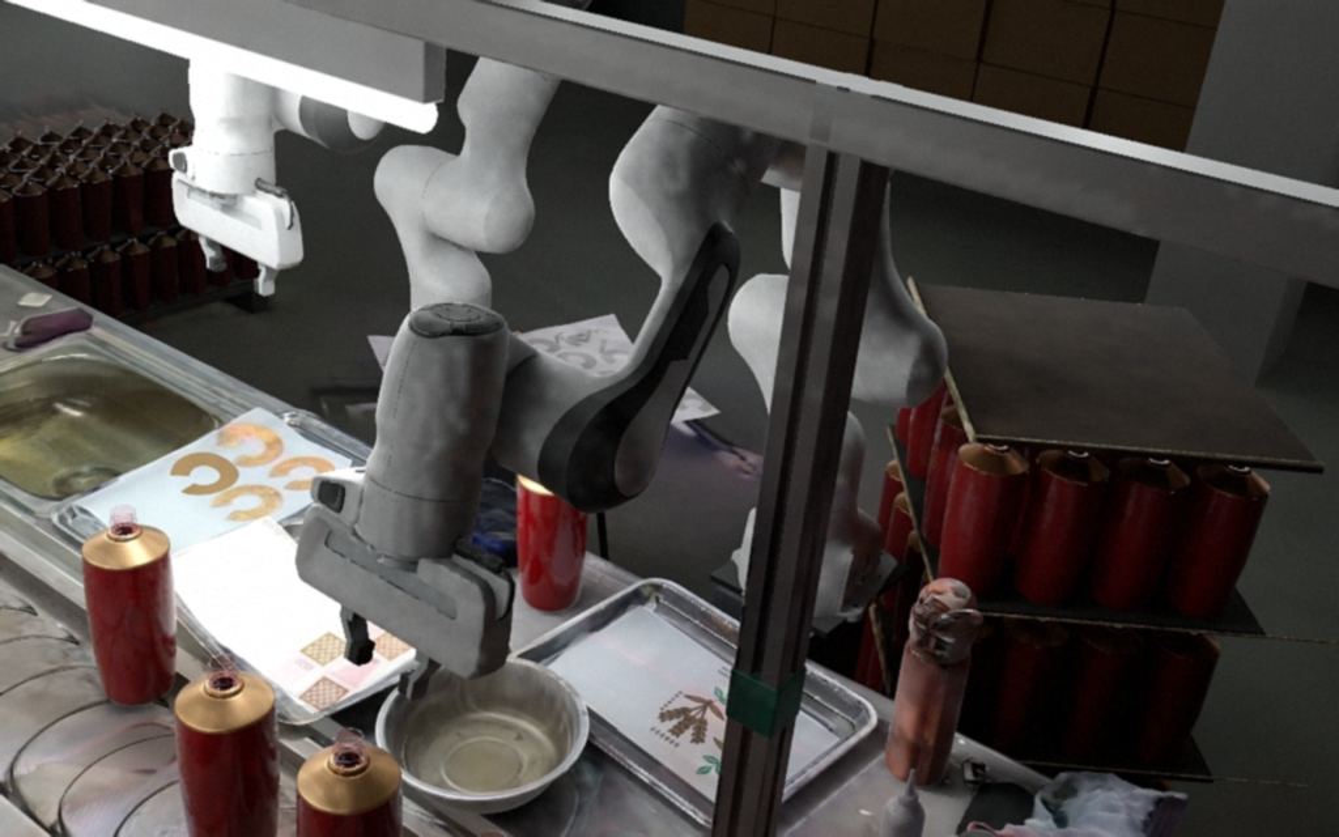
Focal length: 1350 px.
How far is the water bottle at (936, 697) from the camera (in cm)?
128.9
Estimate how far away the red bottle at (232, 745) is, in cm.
104.6
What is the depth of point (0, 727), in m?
1.296
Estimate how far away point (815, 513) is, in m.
0.935
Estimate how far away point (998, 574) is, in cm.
154.5
